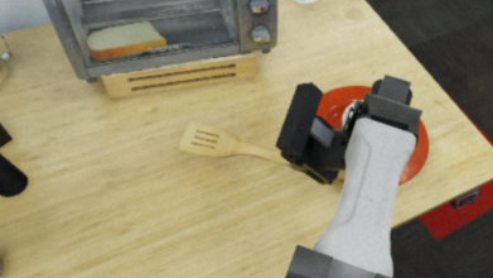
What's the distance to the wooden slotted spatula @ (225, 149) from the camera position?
Depth: 0.722 m.

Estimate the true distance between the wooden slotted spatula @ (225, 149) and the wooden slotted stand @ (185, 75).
Somewhere around 0.226 m.

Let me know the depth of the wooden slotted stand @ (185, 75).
Roughly 0.844 m.

